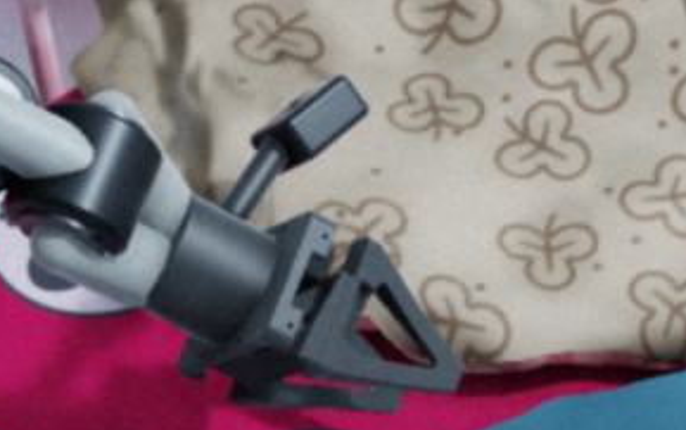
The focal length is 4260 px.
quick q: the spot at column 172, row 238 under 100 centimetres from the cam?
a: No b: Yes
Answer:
a
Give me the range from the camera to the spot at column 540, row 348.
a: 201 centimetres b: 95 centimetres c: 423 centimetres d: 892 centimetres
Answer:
a
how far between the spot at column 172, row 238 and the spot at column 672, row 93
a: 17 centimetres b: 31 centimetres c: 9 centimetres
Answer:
b
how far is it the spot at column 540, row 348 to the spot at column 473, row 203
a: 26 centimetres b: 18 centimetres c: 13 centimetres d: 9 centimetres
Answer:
d
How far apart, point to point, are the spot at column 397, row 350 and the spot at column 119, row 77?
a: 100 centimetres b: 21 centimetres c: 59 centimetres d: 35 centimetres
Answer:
b
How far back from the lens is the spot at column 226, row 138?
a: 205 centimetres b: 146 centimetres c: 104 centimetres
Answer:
a
